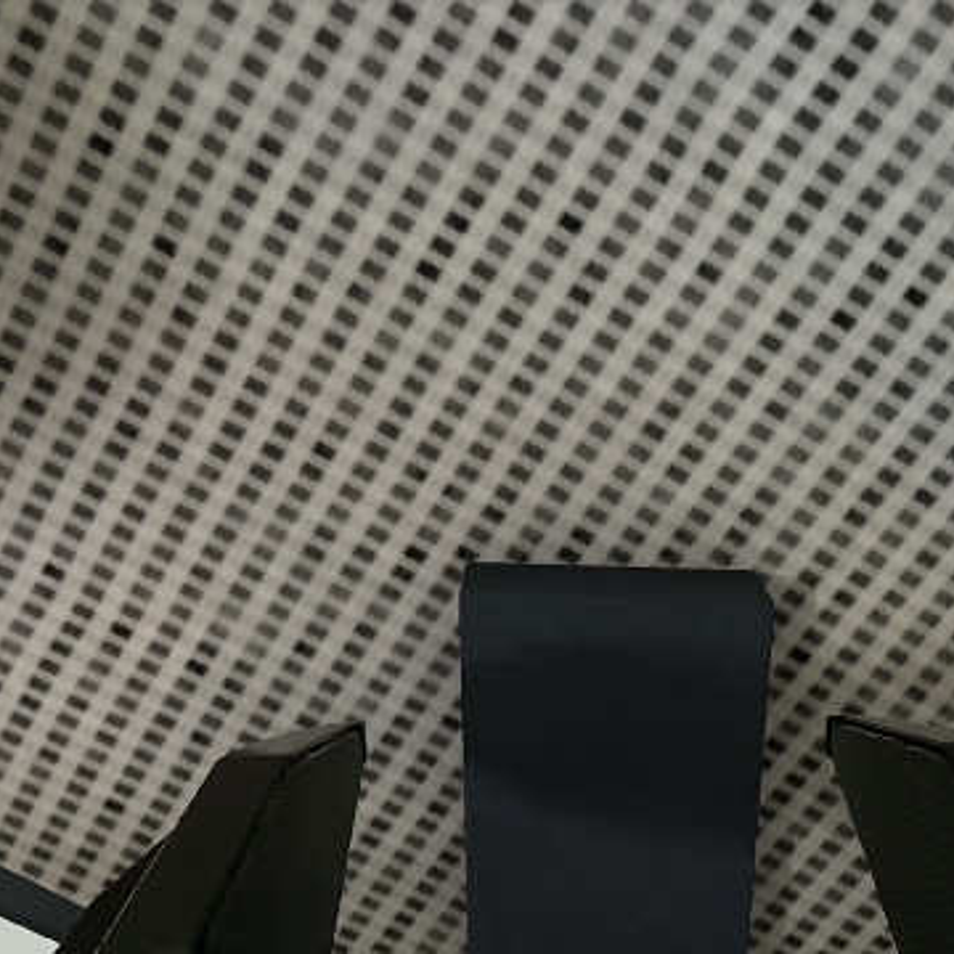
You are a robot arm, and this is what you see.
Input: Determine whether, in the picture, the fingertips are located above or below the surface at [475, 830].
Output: above
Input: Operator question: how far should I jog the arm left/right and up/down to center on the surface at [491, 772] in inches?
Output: 0.5 left; 0.6 down
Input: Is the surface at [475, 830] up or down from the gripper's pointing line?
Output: down
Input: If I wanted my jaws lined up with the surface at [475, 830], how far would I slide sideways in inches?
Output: 0.6 left
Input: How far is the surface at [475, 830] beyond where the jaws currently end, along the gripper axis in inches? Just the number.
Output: 0.5
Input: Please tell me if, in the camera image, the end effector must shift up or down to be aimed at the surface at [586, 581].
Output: up
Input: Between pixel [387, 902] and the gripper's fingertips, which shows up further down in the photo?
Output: pixel [387, 902]
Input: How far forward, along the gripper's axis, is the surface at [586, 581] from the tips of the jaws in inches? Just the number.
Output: 0.6
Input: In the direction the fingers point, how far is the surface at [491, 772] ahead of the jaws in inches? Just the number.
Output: 0.5
